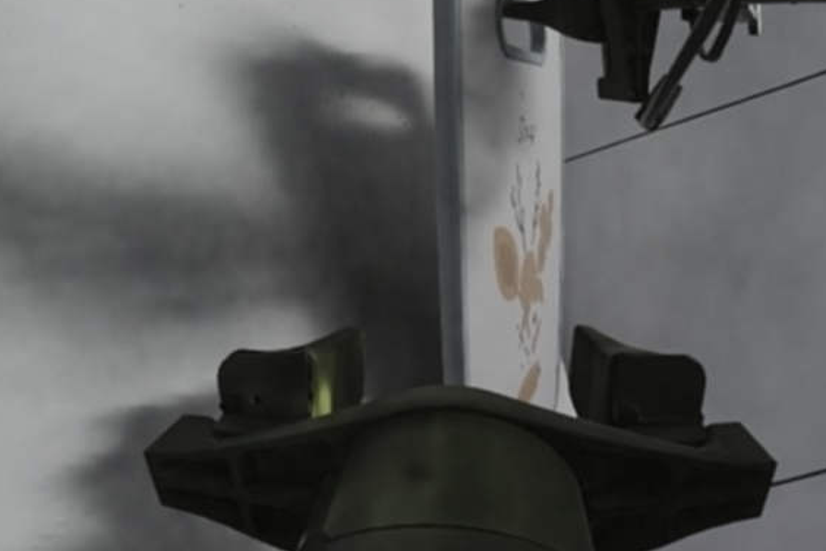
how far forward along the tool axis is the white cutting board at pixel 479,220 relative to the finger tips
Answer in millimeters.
65 mm.
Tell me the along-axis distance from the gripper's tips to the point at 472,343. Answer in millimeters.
54 mm.
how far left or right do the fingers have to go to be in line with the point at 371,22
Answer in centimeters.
Left by 8.1 cm.
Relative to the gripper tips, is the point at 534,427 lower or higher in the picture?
Lower.
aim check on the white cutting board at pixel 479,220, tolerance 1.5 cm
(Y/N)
N.
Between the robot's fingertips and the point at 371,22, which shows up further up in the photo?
The point at 371,22.
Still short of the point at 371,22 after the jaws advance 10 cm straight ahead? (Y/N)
Y.
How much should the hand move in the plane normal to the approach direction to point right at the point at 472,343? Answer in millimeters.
Right by 2 mm, down by 24 mm.
